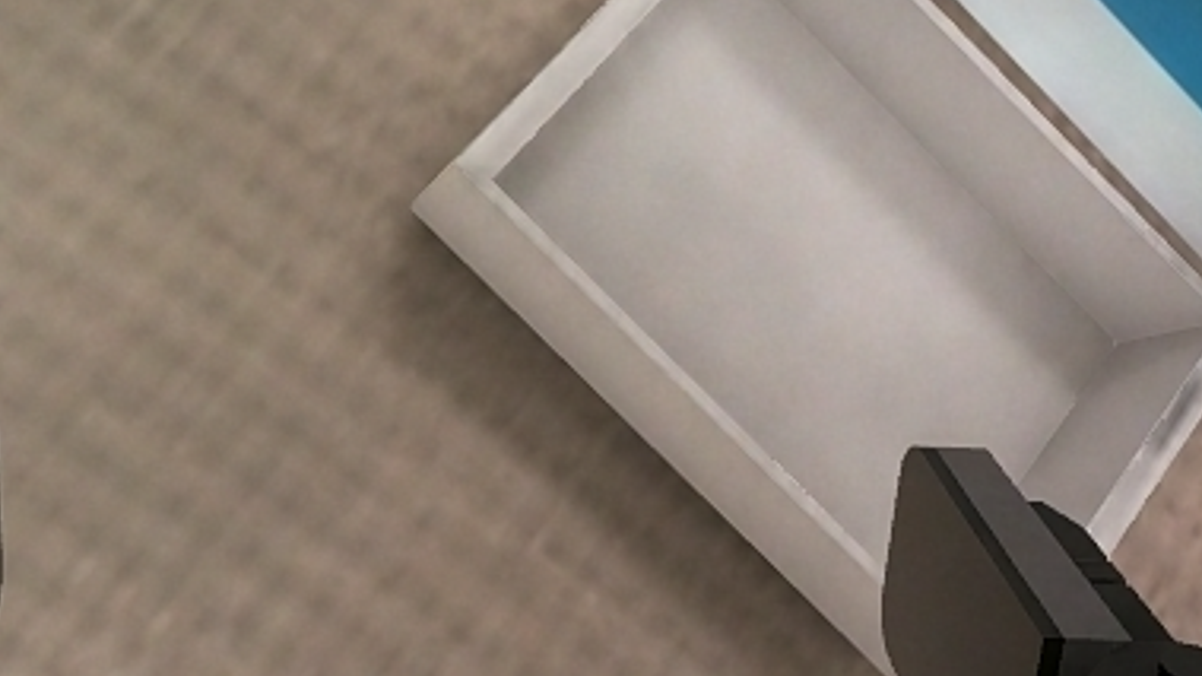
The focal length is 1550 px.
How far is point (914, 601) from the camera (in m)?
0.142
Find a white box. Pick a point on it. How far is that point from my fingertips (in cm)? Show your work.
Where the fingertips would meet: at (452, 491), depth ≈ 15.4 cm
White box: at (813, 160), depth ≈ 31.6 cm
Ahead = object depth - fingertip depth = 31.6 - 15.4 = 16.2 cm
Right of the fingertips ≈ 6.4 cm
Down from the fingertips ≈ -4.6 cm
Total distance = √(ahead² + right² + down²) = √(16.2² + 6.4² + (-4.6)²) = 18.0 cm
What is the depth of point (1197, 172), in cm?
29.2
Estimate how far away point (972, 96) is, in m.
0.301
